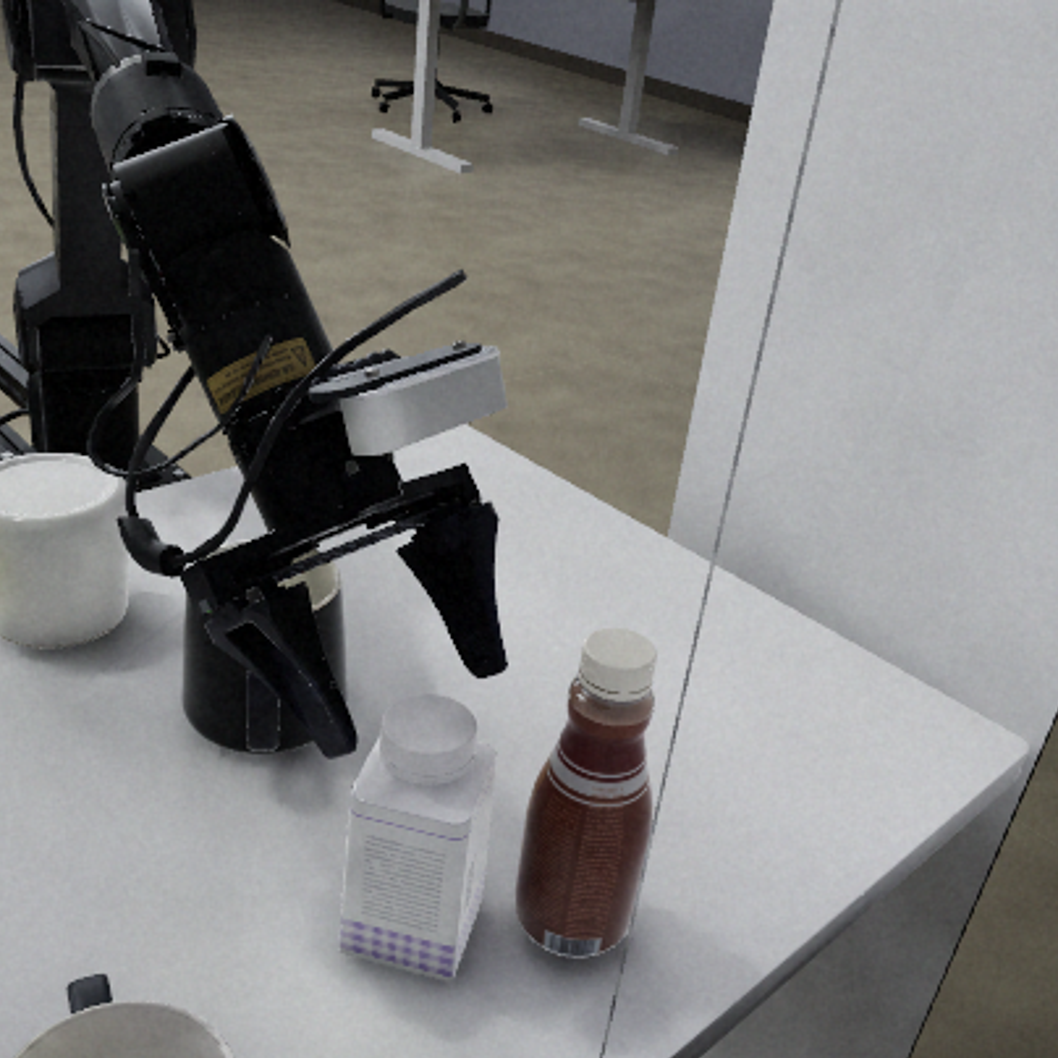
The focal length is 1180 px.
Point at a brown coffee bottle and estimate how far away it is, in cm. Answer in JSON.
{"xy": [556, 896], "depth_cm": 53.1}
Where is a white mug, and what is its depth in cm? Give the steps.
Location: (53, 595)
Opposite edges: (43, 453), (43, 646)
Span in pixels = 646 - 453 = 193 px
True span: about 12.0 cm
Depth = focal length * true span / span in pixels = 1180 * 12.0 / 193 = 73.4 cm
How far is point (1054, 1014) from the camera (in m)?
1.514
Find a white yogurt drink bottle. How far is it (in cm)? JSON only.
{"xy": [394, 820], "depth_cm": 49.5}
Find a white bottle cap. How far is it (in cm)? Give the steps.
Location: (417, 737)
Opposite edges: (379, 739), (476, 739)
Span in pixels = 476 - 379 = 97 px
True span: about 4.0 cm
Depth = focal length * true span / span in pixels = 1180 * 4.0 / 97 = 48.7 cm
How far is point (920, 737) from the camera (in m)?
0.738
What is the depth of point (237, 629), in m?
0.474
